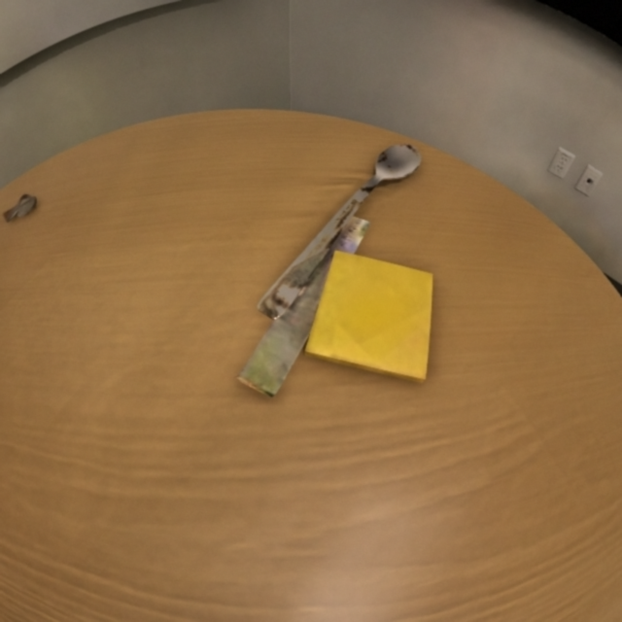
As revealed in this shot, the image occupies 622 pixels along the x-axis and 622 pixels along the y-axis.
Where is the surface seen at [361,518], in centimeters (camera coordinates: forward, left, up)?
(11.8, -2.2, -9.1)

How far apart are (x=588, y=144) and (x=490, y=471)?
4.241 ft

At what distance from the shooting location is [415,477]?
12.8cm

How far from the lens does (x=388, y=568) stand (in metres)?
0.105

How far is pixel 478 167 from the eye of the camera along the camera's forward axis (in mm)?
1074

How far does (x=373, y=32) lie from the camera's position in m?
0.823

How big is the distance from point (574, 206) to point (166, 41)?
151.7 centimetres

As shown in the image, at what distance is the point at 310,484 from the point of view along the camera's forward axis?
127mm

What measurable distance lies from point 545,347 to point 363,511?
150mm

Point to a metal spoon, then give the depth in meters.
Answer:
(275, 297), 0.175 meters

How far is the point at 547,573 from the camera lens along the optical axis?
93mm

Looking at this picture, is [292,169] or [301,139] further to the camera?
[301,139]

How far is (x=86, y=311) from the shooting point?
0.169 metres

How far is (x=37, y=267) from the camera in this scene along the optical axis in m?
0.188

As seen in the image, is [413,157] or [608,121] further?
[608,121]

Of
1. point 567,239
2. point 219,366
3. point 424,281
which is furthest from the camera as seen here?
point 567,239

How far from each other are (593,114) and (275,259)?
1.270 metres

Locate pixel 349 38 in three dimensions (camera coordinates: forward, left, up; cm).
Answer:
(87.7, -14.3, 101.3)
